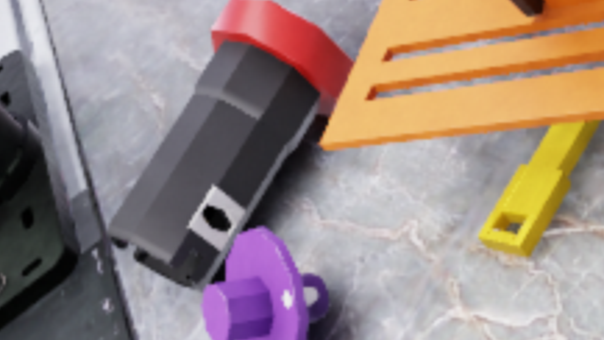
Tell me how far into the scene the surface at x=485, y=296 sits, measured from the camera. Give it in cm. 41.0 centimetres
Depth estimate for the surface at x=427, y=176, please. Give it in cm. 46.4 centimetres
Work out which of the surface at x=597, y=229 and the surface at x=343, y=71 is closer to the camera. The surface at x=597, y=229
Is the purple disc @ x=257, y=313 more remote from the camera than the surface at x=237, y=37? Answer yes or no. No
In three-dimensional space, how far apart are the purple disc @ x=257, y=313 and the surface at x=597, y=229, in cm? 11.5 centimetres
